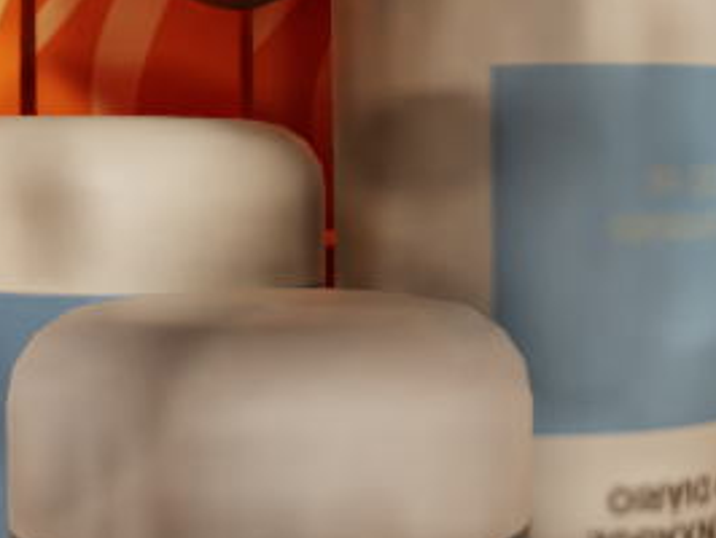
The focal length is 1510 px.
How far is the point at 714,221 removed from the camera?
0.193m

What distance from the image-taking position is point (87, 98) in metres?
0.250

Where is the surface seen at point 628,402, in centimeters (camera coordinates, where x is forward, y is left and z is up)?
(18.8, -3.4, -1.6)

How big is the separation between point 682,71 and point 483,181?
29 millimetres

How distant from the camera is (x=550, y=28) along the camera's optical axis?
18.3 cm

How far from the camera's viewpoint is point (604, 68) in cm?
18.4

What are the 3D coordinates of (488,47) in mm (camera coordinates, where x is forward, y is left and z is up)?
(185, -16, 27)

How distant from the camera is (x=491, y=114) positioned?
7.30 inches

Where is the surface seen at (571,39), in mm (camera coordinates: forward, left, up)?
(183, -26, 28)

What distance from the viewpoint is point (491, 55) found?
7.28 inches

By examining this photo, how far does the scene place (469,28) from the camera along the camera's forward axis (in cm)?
18.6

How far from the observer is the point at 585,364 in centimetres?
18.6

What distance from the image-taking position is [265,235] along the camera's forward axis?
0.660ft
